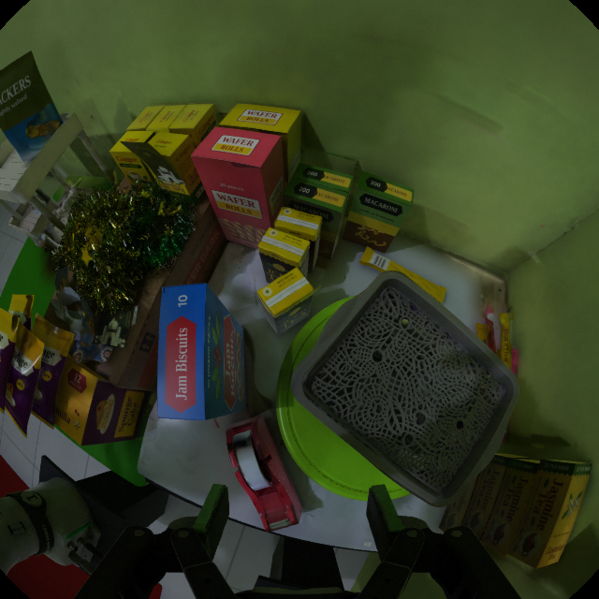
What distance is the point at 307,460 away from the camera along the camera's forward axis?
13.07 inches

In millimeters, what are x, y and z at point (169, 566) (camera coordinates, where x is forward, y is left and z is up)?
(68, 54, -111)

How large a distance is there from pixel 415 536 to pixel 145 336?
0.399 metres

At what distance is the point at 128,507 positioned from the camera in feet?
1.363

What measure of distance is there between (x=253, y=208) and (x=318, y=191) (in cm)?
9.8

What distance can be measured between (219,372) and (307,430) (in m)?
0.149

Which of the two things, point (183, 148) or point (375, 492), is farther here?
point (183, 148)

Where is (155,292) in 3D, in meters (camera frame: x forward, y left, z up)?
(0.367, 0.209, 0.010)

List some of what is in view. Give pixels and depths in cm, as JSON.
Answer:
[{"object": "tea box", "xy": [553, 479], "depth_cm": 18.2}, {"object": "red tape dispenser", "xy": [277, 511], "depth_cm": 31.6}, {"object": "macaroni box", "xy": [372, 205], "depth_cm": 40.4}, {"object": "gray container", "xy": [330, 337], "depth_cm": 28.1}, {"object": "blue box", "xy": [198, 348], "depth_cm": 24.9}]

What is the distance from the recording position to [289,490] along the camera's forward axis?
1.131 ft

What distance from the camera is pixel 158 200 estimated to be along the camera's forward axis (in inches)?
15.33

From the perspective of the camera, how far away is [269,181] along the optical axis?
1.121 ft

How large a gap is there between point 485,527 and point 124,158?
780 mm

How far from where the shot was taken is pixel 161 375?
0.785 feet

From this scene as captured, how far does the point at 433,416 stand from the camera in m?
0.265

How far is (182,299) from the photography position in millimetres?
264

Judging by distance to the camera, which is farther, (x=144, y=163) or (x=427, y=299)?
(x=144, y=163)

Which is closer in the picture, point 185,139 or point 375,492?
point 375,492
